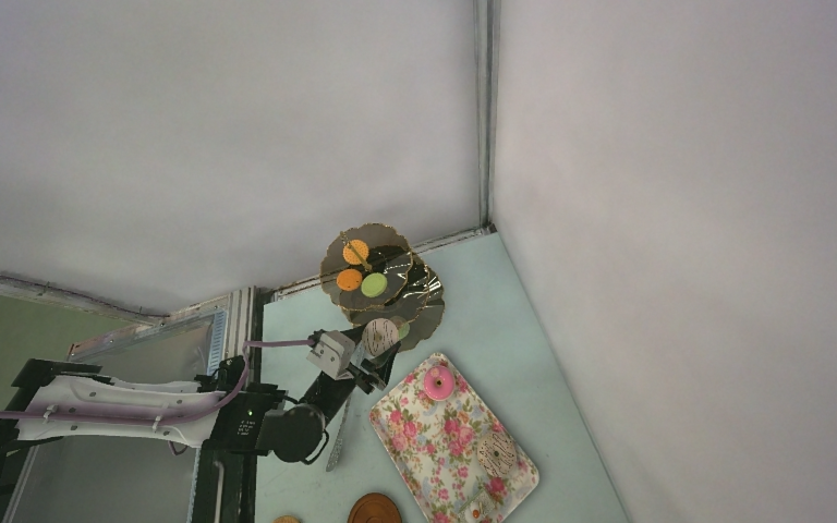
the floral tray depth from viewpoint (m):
0.58
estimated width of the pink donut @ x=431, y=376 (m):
0.07
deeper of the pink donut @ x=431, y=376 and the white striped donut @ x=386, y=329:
pink donut
